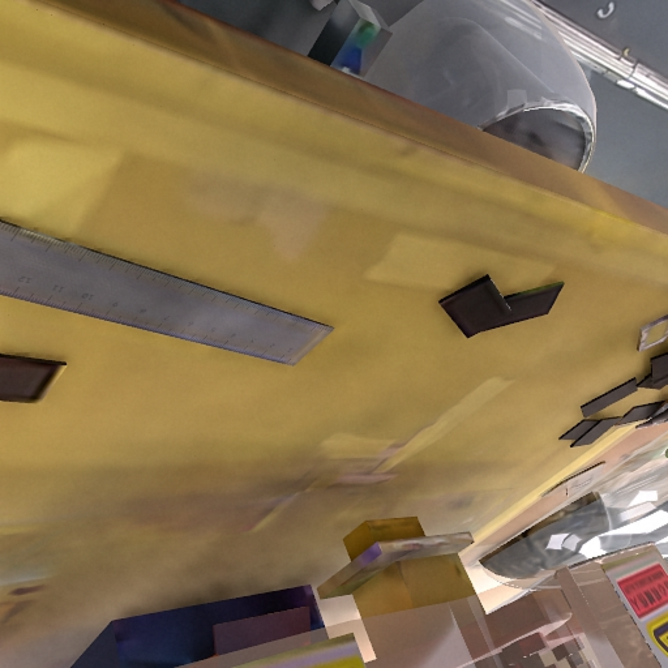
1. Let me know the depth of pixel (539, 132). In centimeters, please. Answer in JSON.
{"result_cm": 120.3}
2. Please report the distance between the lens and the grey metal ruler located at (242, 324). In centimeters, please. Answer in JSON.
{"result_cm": 25.8}
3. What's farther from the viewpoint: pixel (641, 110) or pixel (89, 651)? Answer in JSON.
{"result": "pixel (641, 110)"}
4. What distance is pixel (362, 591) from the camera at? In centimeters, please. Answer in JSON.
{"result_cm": 37.7}
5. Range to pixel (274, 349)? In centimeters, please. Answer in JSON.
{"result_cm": 27.9}
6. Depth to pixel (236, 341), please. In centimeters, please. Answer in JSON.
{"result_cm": 26.6}
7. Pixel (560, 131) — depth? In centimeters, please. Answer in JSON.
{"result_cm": 114.9}
